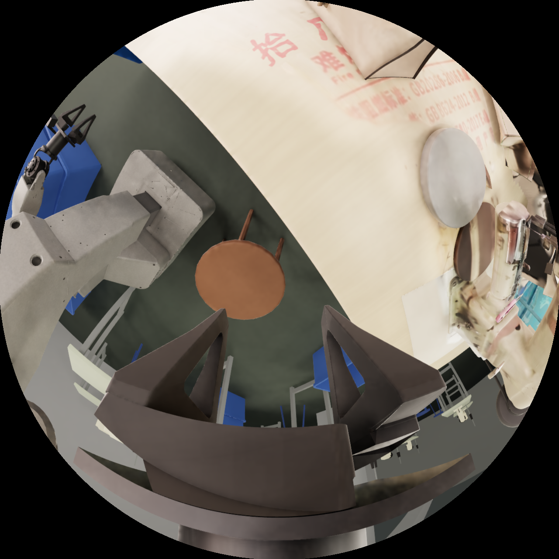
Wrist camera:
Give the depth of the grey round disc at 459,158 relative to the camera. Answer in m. I'd estimate 0.177m.
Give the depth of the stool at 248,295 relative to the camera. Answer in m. I'd estimate 0.683m.
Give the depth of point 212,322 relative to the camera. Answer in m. I'd estimate 0.089m.
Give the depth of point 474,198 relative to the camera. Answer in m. I'd estimate 0.209m.
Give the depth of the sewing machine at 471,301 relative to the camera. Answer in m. I'd estimate 0.305m.
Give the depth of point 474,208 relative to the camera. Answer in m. I'd estimate 0.219m.
